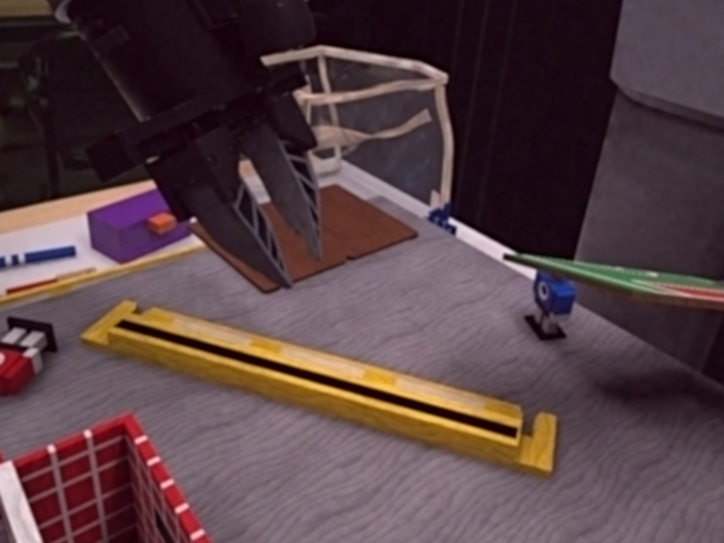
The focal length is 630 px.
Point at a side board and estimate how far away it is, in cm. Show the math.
Pixel: (350, 393)
Edge pixels: (102, 318), (553, 447)
Span in the image = √((553 - 102)² + (447 - 318)²) = 469 px
Physical span ≈ 27.5 cm
Distance from the camera = focal length · physical span / span in the image = 630 · 27.5 / 469 = 36.9 cm
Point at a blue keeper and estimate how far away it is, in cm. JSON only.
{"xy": [550, 291], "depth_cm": 41.3}
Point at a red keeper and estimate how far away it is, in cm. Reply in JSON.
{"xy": [16, 344], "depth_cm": 34.5}
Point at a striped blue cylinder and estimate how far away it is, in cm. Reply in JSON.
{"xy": [24, 260], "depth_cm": 68.9}
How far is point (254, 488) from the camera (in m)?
0.299
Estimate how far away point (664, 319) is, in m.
0.537
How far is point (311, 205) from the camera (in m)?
0.350
